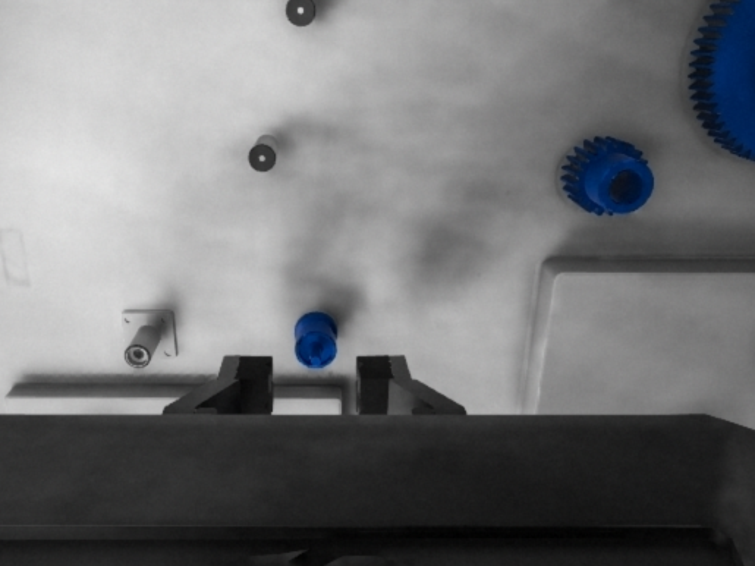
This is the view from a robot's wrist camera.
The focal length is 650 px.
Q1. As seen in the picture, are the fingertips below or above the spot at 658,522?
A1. above

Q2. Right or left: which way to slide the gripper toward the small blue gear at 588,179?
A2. right

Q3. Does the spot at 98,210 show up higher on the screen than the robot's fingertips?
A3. yes

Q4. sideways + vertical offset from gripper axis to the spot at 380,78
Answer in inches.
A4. 0.8 to the right, then 3.4 up

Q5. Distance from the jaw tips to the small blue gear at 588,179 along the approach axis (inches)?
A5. 0.3

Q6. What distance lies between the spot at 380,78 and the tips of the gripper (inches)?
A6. 3.6

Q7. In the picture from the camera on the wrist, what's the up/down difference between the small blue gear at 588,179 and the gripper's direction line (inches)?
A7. 2.3 up

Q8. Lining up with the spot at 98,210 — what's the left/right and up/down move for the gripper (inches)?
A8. 2.7 to the left, then 1.8 up

